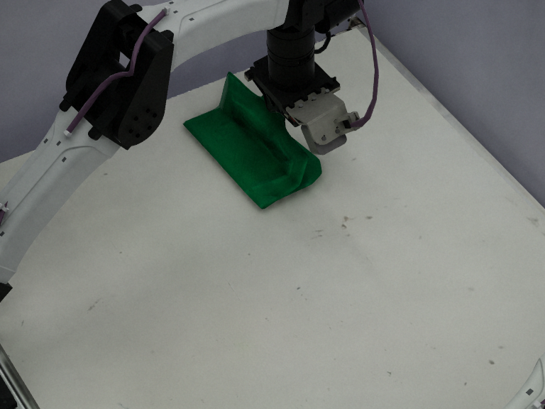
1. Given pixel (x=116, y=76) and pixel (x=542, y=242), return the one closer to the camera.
Pixel (x=116, y=76)
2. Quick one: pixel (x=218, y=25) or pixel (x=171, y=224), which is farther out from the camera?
Pixel (x=171, y=224)
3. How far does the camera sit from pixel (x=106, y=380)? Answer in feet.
Around 4.9 ft
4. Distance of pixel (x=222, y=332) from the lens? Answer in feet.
Around 5.1 ft
